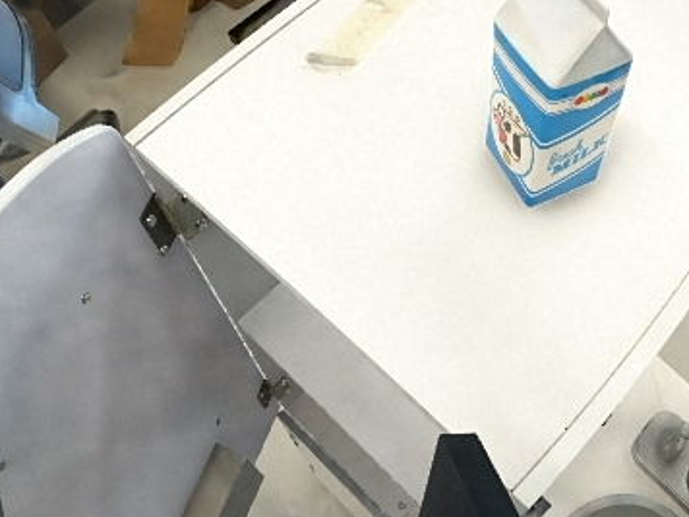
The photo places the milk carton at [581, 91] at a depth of 23 centimetres.
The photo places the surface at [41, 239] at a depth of 29 centimetres.
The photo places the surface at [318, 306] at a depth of 28 centimetres.
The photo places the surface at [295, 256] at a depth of 29 centimetres.
